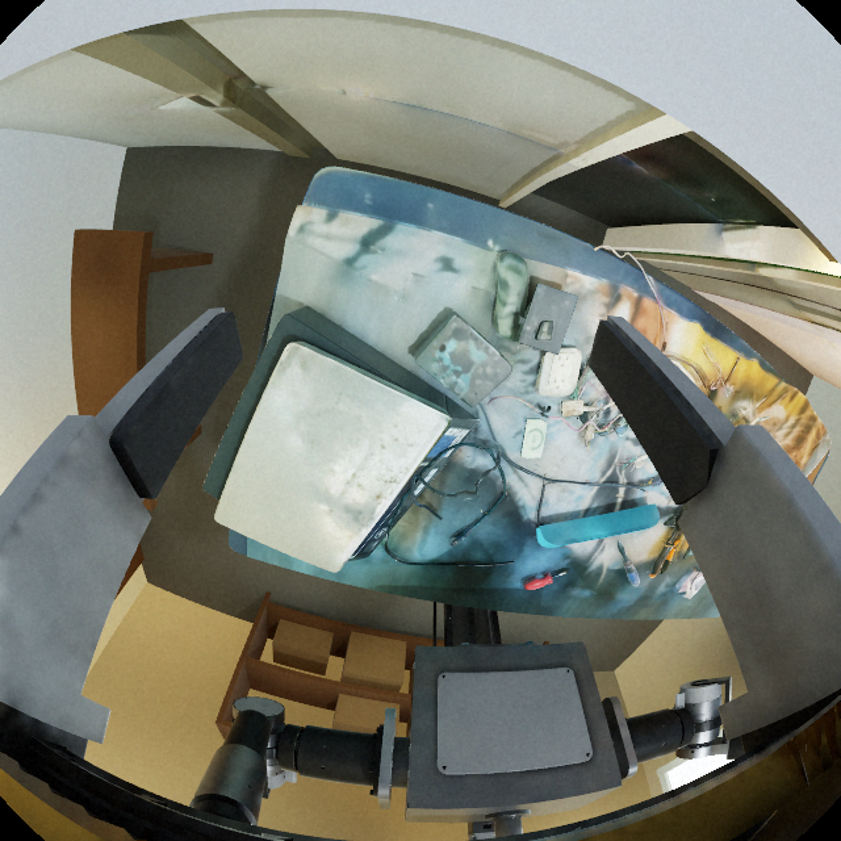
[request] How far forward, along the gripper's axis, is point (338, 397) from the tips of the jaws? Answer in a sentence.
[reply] Along the gripper's pointing direction, point (338, 397) lies ahead of the fingertips by 307 mm.
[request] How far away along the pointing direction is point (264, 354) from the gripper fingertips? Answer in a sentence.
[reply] The along-axis distance from the fingertips to point (264, 354) works out to 347 mm.
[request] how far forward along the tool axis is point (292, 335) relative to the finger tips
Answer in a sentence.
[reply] Depth-wise, along the approach, point (292, 335) lies in front of the fingers by 352 mm.
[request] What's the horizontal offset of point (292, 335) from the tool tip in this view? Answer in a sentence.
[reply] Measured sideways from the fingers, the position of point (292, 335) is 153 mm left.
